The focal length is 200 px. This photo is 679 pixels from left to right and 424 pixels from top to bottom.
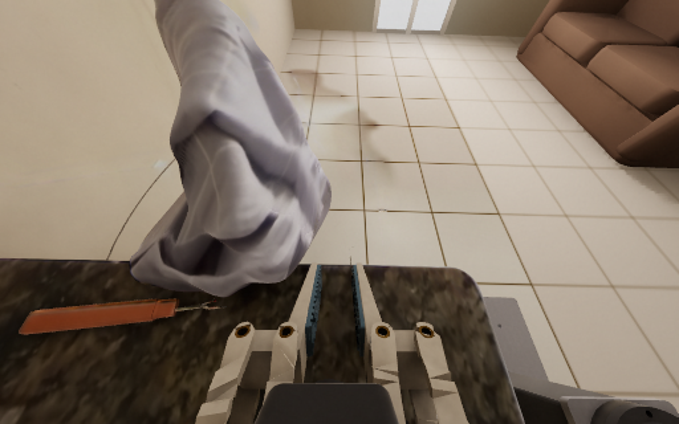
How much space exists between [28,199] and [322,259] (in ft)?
2.917

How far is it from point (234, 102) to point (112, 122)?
0.709 m

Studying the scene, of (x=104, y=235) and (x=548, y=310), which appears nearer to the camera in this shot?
(x=104, y=235)

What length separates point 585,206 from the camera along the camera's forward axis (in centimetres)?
126.0

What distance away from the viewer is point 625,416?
22.6 centimetres

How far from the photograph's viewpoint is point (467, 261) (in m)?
1.057

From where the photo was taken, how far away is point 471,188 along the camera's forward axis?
1312mm

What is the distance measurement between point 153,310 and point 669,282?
2.060 meters

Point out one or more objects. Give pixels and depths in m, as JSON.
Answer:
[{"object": "orange seam ripper", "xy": [48, 317], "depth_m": 0.143}, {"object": "grey cloth", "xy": [220, 138], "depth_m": 0.125}]

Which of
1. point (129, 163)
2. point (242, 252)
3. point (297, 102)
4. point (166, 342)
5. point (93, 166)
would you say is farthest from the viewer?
point (297, 102)

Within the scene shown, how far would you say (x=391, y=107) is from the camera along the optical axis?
176.3 cm

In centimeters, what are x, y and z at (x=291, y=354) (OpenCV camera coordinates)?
(-1.8, 5.4, 7.4)

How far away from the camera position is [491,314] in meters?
0.666

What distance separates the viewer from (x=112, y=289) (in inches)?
6.34

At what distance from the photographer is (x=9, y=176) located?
381mm

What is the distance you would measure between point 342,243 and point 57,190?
0.949 m

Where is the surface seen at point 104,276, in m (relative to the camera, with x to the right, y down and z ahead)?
(-0.198, 0.054, 0.166)

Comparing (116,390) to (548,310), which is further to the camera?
(548,310)
